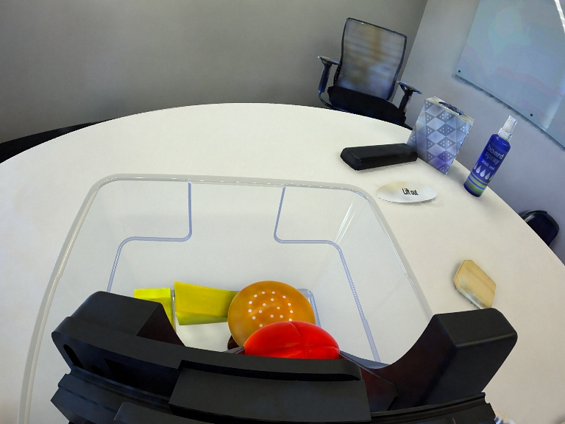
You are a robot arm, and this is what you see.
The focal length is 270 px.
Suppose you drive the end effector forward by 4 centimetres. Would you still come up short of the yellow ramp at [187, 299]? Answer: Yes
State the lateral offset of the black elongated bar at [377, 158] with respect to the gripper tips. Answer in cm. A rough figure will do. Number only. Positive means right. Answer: 14
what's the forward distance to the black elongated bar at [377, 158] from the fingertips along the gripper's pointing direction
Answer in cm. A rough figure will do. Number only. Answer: 37
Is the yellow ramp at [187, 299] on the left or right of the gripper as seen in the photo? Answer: left
